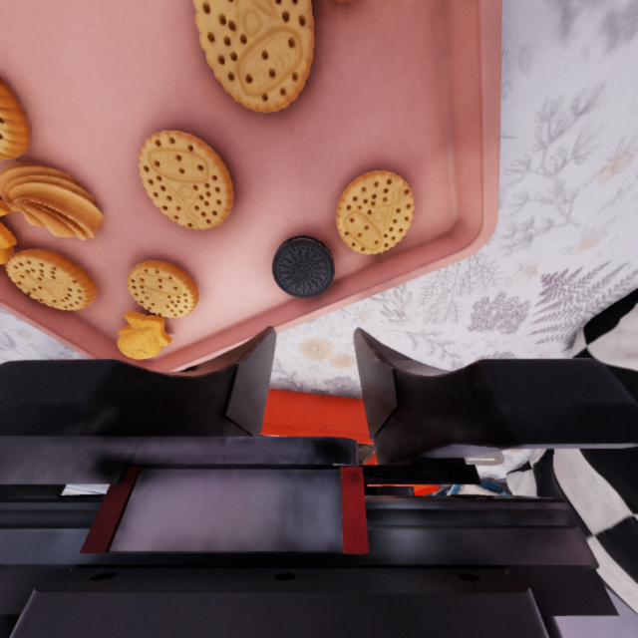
The z-distance from the camera to the surface at x=436, y=359 is 27.3 cm.
Of the orange cookie seen at x=146, y=330 and the swirl cookie seen at x=44, y=191, the one in front from the camera's view is the swirl cookie.
The estimated depth of the black round cookie seen at x=306, y=273 from the camera is 16.0 cm.
